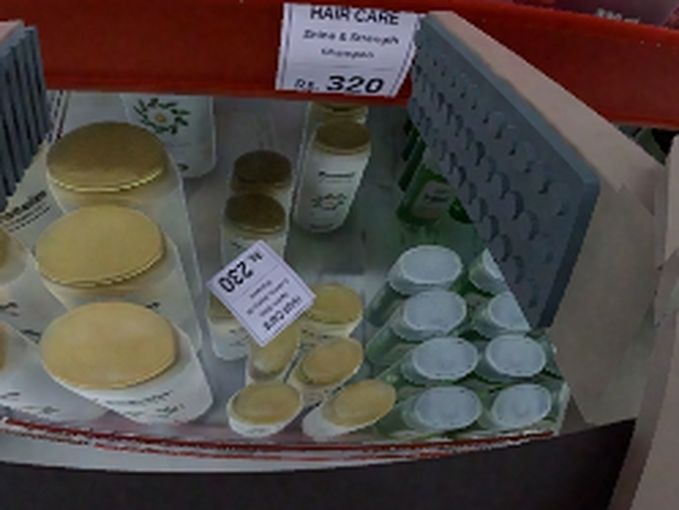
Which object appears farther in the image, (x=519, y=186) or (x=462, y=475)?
(x=519, y=186)

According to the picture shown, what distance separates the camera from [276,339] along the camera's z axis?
31.4cm

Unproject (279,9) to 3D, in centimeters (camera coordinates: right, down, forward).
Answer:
(-1.5, -6.6, 14.8)

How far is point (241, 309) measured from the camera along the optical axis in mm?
313

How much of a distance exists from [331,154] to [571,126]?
316 millimetres

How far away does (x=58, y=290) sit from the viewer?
0.795 ft

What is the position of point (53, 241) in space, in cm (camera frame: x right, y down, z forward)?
(-12.3, -0.3, 23.3)

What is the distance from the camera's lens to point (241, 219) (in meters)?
0.335

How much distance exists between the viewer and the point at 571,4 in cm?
16.1

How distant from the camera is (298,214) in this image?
464 mm

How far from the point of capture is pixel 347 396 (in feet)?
1.014

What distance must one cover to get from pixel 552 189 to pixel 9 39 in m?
0.078

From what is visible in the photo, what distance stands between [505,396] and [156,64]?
0.900 feet

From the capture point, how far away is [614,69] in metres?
0.177

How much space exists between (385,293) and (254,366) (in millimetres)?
122

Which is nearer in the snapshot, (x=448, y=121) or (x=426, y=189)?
(x=448, y=121)

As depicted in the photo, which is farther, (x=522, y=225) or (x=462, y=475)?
(x=522, y=225)
